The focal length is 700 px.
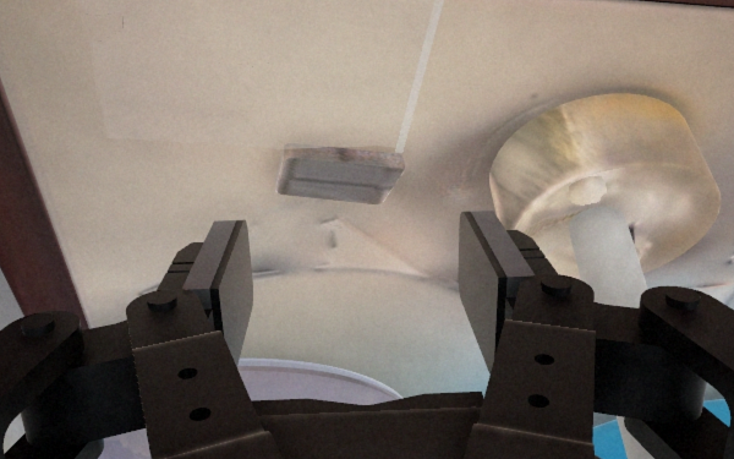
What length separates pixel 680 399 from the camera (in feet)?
0.366

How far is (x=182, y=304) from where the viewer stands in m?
0.115

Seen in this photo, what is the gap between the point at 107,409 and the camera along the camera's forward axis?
0.365 feet

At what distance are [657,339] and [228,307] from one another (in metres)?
0.074

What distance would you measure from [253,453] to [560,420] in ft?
0.110

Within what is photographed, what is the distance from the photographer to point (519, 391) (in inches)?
3.24

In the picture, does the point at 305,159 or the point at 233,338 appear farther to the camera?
the point at 305,159

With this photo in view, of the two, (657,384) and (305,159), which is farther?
(305,159)

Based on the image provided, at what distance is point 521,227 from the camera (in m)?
0.182

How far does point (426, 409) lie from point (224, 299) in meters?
0.052

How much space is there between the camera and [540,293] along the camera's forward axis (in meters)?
0.116

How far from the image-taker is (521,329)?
95mm

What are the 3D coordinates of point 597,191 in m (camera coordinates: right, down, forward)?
(0.055, -0.009, 0.169)

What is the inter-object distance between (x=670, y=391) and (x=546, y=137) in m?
0.079

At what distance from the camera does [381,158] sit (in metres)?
0.187

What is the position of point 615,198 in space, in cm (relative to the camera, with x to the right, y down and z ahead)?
(6.2, -0.8, 17.6)

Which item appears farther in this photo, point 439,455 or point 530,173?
point 530,173

